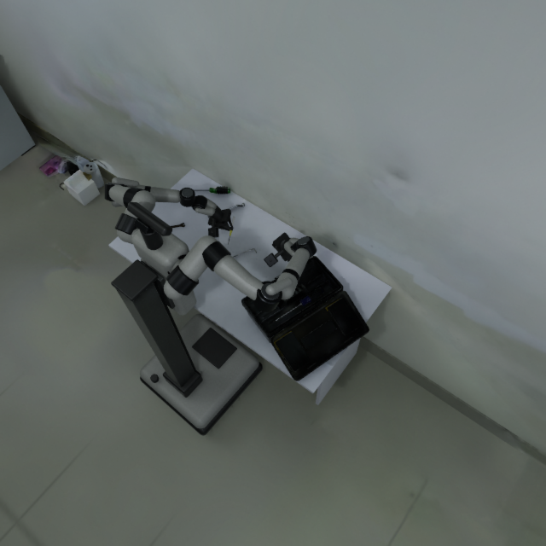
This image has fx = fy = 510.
**what depth is the black toolbox at (321, 322) at
a. 333 cm
b. 214 cm**
b.

**Please tell me the depth of the point at (226, 394) as seen from the camera.
a. 163 cm
b. 262 cm
c. 421 cm**
b.

**The point at (156, 188): less than 100 cm from camera?
a. No
b. Yes**
a.

